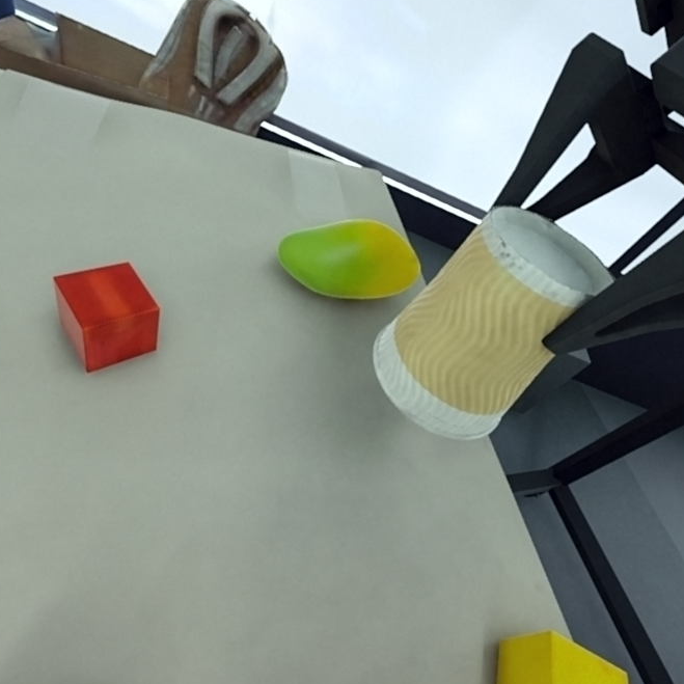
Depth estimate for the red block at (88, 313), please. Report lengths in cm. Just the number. 21.0
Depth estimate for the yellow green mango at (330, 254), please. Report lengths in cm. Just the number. 30.7
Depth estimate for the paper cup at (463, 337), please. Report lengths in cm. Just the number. 16.3
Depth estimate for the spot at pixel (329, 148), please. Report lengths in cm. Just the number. 125.3
